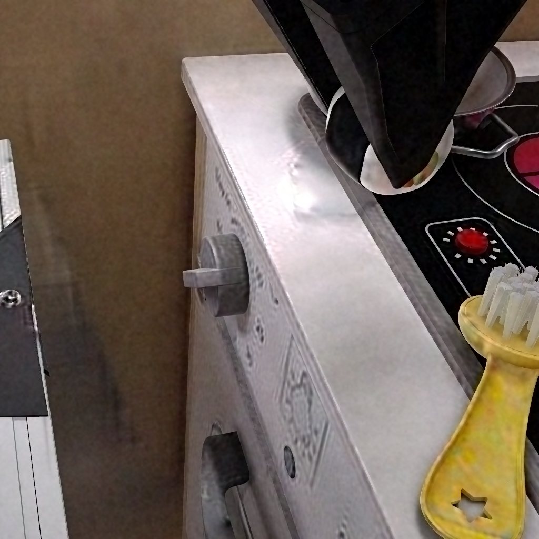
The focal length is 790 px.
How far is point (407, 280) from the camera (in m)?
0.28
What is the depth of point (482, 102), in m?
0.35
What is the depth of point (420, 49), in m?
0.20
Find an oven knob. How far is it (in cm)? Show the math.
Pixel: (231, 275)
Edges: (211, 235), (221, 316)
Apparent span = √((221 − 211)² + (316 − 235)²) = 82 px
Actual span ≈ 3.7 cm
Distance = focal length × actual span ÷ apparent span = 790 × 3.7 ÷ 82 = 35.6 cm
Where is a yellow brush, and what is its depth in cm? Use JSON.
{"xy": [496, 435], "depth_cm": 22.8}
